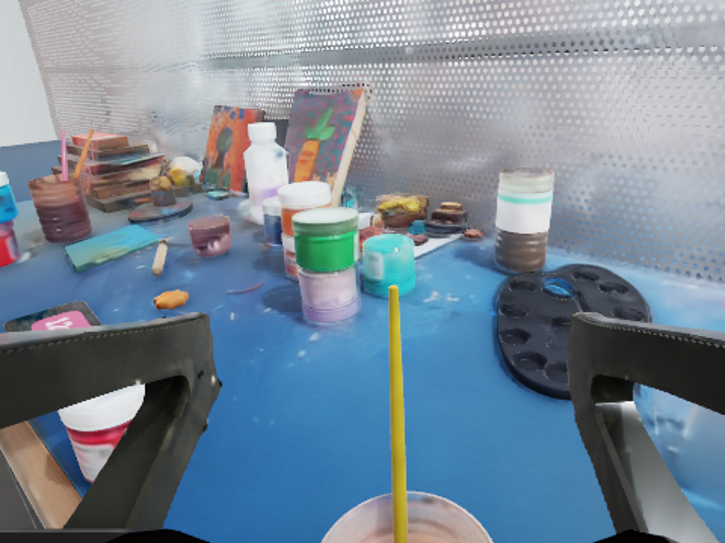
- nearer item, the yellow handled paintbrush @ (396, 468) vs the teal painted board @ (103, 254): The yellow handled paintbrush.
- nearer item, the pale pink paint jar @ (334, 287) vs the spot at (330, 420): The spot at (330, 420).
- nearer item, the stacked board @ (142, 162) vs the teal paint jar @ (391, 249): The teal paint jar.
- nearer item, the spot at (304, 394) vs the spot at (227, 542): The spot at (227, 542).
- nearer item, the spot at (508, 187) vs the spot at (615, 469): The spot at (615, 469).
